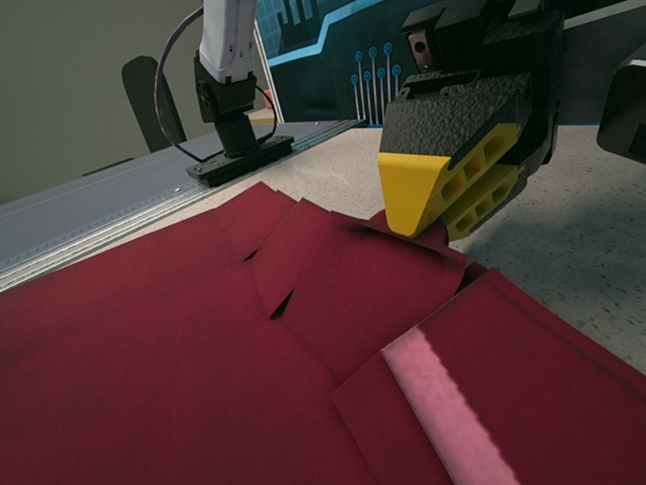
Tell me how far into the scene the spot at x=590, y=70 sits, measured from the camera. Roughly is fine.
11cm.
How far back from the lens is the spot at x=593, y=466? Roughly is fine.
7cm.
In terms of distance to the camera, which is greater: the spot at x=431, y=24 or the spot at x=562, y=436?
The spot at x=431, y=24.
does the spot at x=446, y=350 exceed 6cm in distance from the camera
Yes.
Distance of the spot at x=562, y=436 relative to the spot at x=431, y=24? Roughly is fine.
17cm.
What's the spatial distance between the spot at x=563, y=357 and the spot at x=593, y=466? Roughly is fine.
3cm.
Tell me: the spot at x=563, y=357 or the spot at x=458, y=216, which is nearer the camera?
The spot at x=563, y=357.
